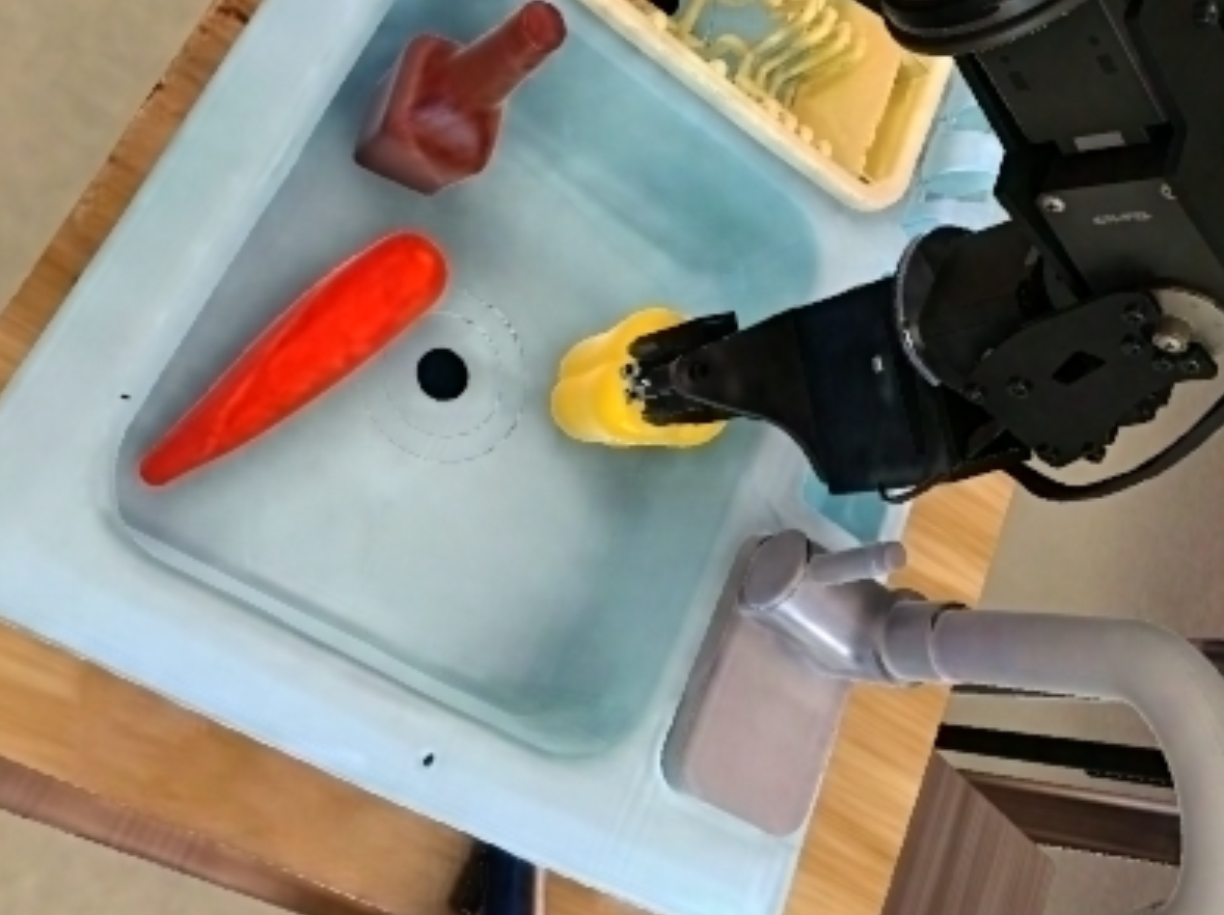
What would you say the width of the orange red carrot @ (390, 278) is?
approx. 2.5 cm
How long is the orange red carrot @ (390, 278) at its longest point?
approx. 11.0 cm
